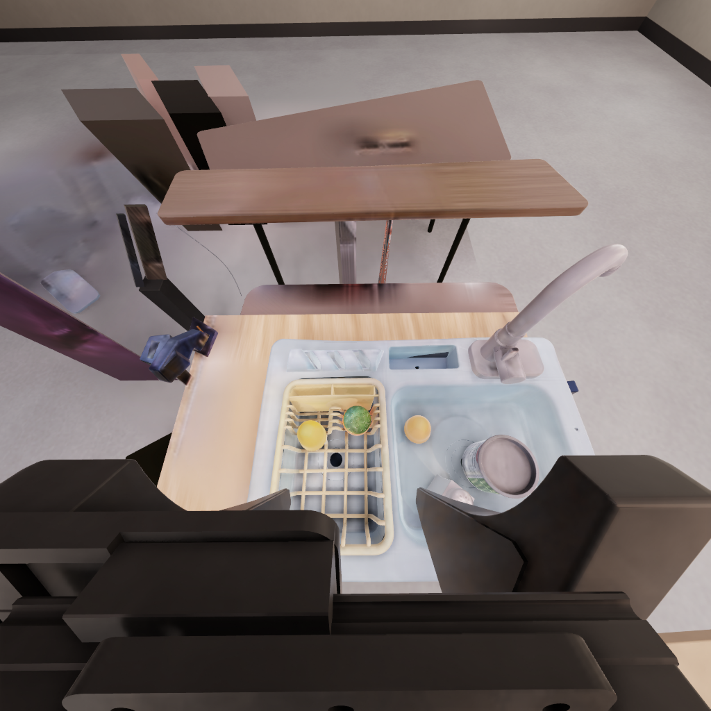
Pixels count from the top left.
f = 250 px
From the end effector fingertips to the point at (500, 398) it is 30.1 cm.
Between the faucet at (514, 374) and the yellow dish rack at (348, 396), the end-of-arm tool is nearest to the yellow dish rack.
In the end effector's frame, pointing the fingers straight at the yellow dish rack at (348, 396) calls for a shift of 0.7 cm to the left and 3.8 cm down.
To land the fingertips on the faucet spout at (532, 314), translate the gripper 17.3 cm to the right, 7.5 cm up and 13.6 cm forward.
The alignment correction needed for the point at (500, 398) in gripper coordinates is 21.0 cm to the right and 6.3 cm down.
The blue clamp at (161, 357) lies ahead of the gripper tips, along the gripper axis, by 22.8 cm.
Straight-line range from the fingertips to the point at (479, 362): 25.6 cm.
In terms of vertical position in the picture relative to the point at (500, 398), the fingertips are further down.
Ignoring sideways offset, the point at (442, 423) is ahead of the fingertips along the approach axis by 19.2 cm.
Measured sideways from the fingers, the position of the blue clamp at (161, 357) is 27.4 cm to the left.
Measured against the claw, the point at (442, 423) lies right.
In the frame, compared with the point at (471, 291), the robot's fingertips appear lower.
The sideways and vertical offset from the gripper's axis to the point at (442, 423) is 12.6 cm to the right and 9.6 cm down.
